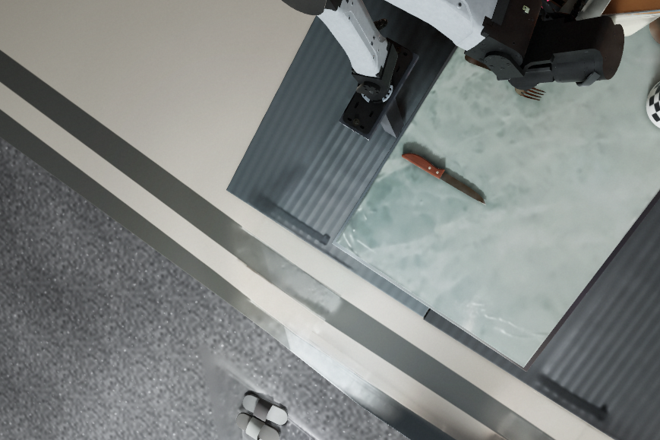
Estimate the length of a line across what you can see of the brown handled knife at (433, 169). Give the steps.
Real size ≈ 19.3 cm
Edge pixels: (405, 153), (481, 197)
Size in the image = √((481 - 405)² + (197 - 153)²) = 88 px
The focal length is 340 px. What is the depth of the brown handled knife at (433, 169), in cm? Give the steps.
Depth = focal length · real size / size in the image = 340 · 19.3 / 88 = 74.6 cm
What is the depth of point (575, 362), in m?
1.029
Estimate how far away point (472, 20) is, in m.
0.375
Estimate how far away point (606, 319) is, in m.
1.007
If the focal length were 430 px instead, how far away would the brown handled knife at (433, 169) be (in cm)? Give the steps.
Depth = focal length · real size / size in the image = 430 · 19.3 / 88 = 94.3 cm
